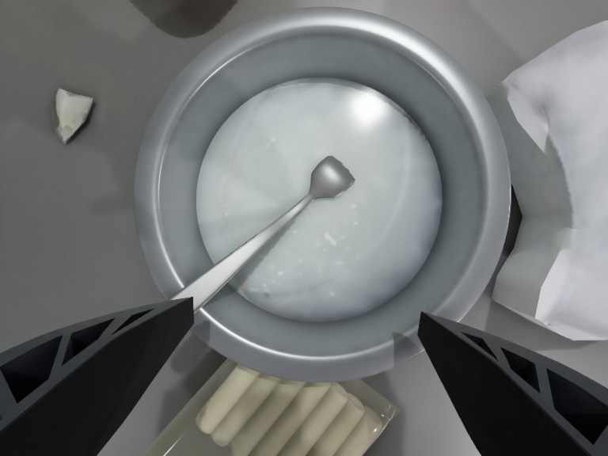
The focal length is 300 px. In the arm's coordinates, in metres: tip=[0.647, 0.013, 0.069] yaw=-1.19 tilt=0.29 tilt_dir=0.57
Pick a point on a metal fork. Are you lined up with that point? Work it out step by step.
Metal fork: pixel (207, 283)
Going straight down, the gripper lands at: (311, 302)
Gap right in the image: about -0.052 m
Gap up in the image: about 0.011 m
Image right, in the arm's axes = (cos(yaw), sin(yaw)) = (cos(-1.19), sin(-1.19)) = (0.372, -0.928)
Image up, in the arm's axes = (-sin(yaw), cos(yaw)) = (0.928, 0.372)
Move = gap right * image right + gap up * image up = -0.052 * (0.372, -0.928) + 0.011 * (0.928, 0.372) = (-0.009, 0.052) m
Target = tip + move = (0.647, 0.013) + (-0.009, 0.052) = (0.638, 0.065) m
Length of the move = sqrt((-0.009)^2 + 0.052^2) = 0.053 m
Lined up (within 0.02 m)? 0.053 >= 0.02, so no
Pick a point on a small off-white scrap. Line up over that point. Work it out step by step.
Small off-white scrap: pixel (64, 109)
Going straight down, the gripper lands at: (311, 302)
Gap right in the image: about -0.191 m
Gap up in the image: about 0.124 m
Image right, in the arm's axes = (cos(yaw), sin(yaw)) = (cos(-1.19), sin(-1.19)) = (0.372, -0.928)
Image up, in the arm's axes = (-sin(yaw), cos(yaw)) = (0.928, 0.372)
Move = gap right * image right + gap up * image up = -0.191 * (0.372, -0.928) + 0.124 * (0.928, 0.372) = (0.044, 0.223) m
Target = tip + move = (0.647, 0.013) + (0.044, 0.223) = (0.691, 0.236) m
Length of the move = sqrt(0.044^2 + 0.223^2) = 0.227 m
Lined up before the move (within 0.02 m)? 0.227 >= 0.02, so no
